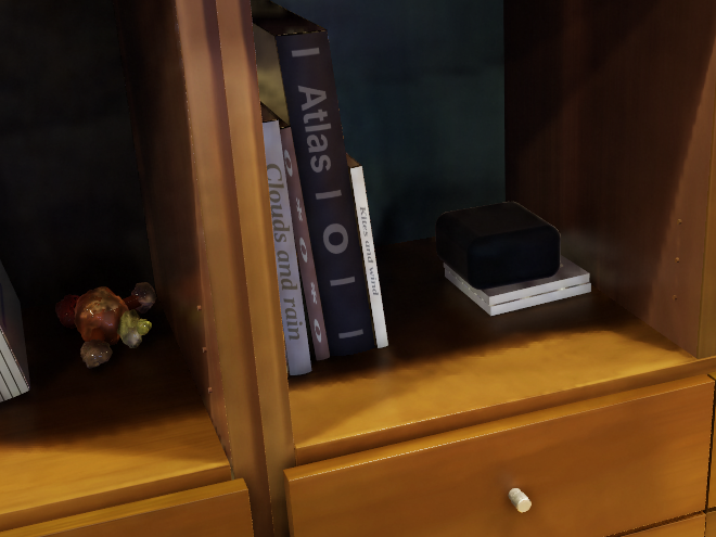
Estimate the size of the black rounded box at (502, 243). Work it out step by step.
Actual size: about 11.9 cm
Edge pixels: (437, 255), (560, 234)
Apparent size = sqrt((560 - 437)^2 + (255 - 234)^2) = 125 px
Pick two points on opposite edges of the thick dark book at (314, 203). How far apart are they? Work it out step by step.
Actual size: about 28.0 cm
Edge pixels: (285, 8), (337, 355)
Apparent size = sqrt((337 - 285)^2 + (355 - 8)^2) = 351 px
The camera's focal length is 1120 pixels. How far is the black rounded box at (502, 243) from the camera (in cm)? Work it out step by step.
Depth = focal length * actual size / apparent size = 1120 * 11.9 / 125 = 106.6 cm
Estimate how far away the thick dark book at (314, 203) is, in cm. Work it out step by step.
Depth = focal length * actual size / apparent size = 1120 * 28.0 / 351 = 89.3 cm
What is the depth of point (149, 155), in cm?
94.0
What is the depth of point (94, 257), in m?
1.07
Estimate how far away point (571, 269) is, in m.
1.02
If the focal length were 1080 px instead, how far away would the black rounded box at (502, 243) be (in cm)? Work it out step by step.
Depth = focal length * actual size / apparent size = 1080 * 11.9 / 125 = 102.8 cm
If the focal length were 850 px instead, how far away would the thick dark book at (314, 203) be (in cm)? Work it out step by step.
Depth = focal length * actual size / apparent size = 850 * 28.0 / 351 = 67.8 cm
